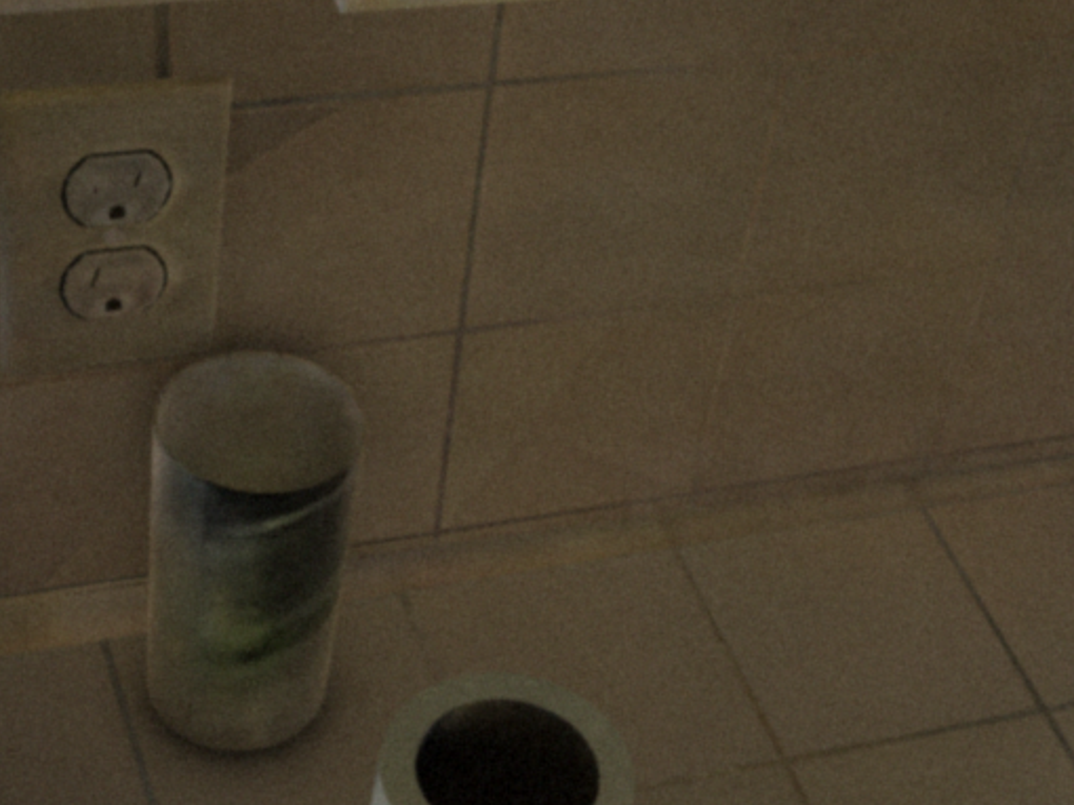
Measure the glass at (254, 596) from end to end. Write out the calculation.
Real span ≈ 14.6 cm
Edge pixels: (251, 749), (261, 350)
Span in pixels = √((261 − 251)² + (749 − 350)²) = 399 px
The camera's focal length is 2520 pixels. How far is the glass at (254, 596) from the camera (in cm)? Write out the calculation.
Distance = focal length × real span / span in pixels = 2520 × 14.6 / 399 = 92.2 cm
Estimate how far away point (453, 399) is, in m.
0.930
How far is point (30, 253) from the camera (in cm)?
80.5
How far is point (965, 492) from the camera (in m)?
1.074
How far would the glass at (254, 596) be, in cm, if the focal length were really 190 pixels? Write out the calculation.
Distance = focal length × real span / span in pixels = 190 × 14.6 / 399 = 7.0 cm
